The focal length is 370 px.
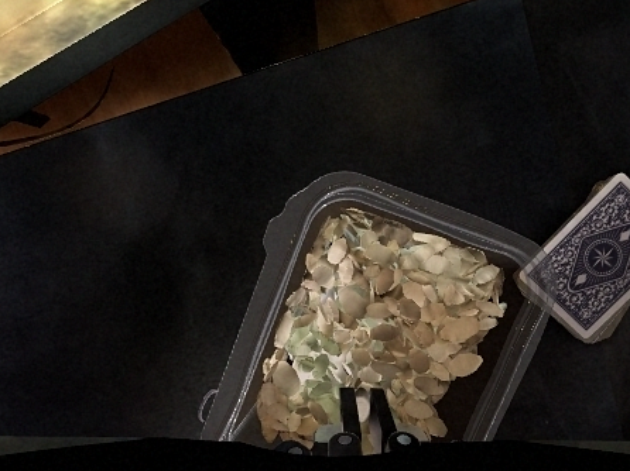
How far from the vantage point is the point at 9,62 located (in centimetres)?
22.3

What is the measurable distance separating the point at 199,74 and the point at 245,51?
682 mm

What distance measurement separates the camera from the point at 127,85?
98.7cm

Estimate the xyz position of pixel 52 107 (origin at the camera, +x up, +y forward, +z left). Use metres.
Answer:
(0.323, 0.998, 0.672)

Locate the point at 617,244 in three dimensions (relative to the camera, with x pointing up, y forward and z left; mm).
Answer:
(-7, 229, -190)

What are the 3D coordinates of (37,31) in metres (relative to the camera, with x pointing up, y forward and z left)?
(0.110, 0.213, 0.150)

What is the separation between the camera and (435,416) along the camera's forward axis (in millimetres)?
208

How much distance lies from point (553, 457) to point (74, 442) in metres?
0.02

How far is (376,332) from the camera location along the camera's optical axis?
20.0 cm

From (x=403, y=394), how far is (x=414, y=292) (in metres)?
0.06

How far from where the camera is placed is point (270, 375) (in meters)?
0.21

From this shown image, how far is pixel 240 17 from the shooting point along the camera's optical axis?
32.1cm

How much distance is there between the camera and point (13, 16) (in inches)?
8.02

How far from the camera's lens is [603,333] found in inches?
9.57

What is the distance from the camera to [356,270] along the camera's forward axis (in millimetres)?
211
